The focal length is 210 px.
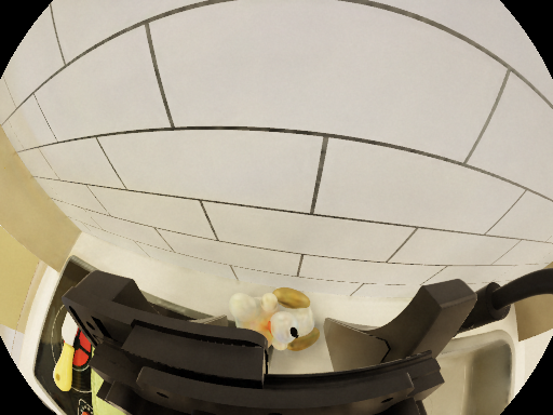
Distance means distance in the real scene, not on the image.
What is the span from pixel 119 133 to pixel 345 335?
148 millimetres

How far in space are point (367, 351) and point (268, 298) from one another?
75 mm

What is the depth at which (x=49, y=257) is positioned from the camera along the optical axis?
146 millimetres

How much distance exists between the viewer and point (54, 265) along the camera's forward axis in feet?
0.505

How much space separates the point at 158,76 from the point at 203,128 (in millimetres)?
23

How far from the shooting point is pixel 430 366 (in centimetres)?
2.8

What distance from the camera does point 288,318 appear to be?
12.3 cm

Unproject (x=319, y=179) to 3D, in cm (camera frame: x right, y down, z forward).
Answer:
(1.4, -0.9, 7.0)

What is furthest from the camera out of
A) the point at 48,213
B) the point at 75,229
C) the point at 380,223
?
the point at 75,229

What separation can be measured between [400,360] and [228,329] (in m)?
0.038

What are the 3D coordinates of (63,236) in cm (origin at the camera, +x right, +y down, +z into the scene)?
(-27.8, 3.7, 17.0)

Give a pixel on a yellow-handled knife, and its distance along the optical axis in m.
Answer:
(73, 329), 0.117 m

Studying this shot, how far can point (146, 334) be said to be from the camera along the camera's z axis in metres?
0.032

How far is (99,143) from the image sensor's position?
0.070m

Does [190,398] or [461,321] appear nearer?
[190,398]

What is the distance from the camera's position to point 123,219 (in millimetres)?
129

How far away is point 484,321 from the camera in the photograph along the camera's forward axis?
8.5 centimetres
